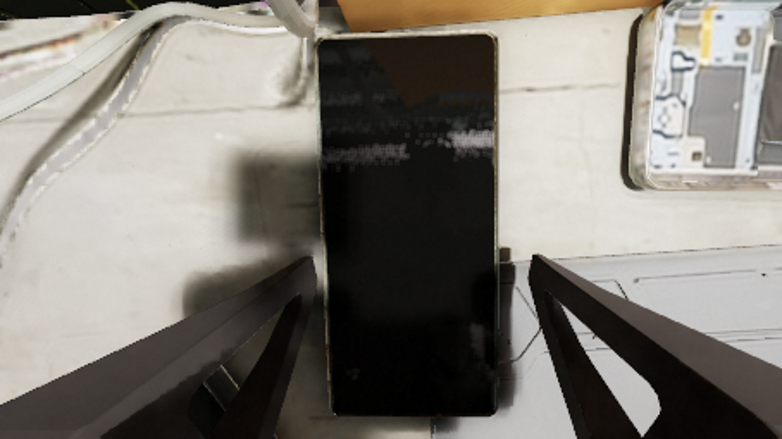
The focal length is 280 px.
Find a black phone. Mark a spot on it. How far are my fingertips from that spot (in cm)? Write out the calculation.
Where the fingertips would meet: pixel (422, 267), depth ≈ 11.6 cm
Black phone: pixel (438, 100), depth ≈ 11.4 cm
Forward = object depth − fingertip depth = 11.4 − 11.6 = -0.2 cm
Right of the fingertips ≈ 0.7 cm
Down from the fingertips ≈ -6.9 cm
Total distance = √(forward² + right² + down²) = √((-0.2)² + 0.7² + (-6.9)²) = 6.9 cm
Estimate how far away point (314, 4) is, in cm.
9.3
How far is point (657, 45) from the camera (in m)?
0.11
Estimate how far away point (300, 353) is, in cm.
13.8
